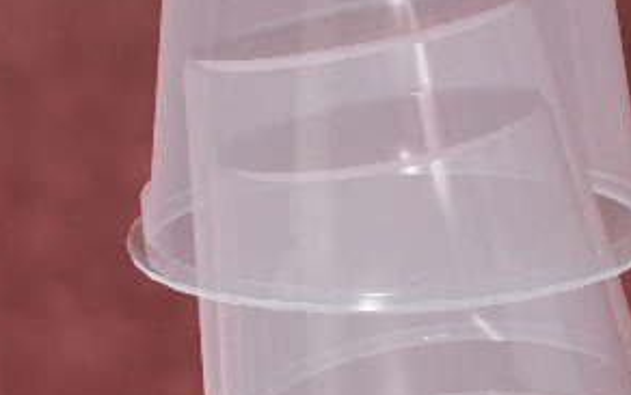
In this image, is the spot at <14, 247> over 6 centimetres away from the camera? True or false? true
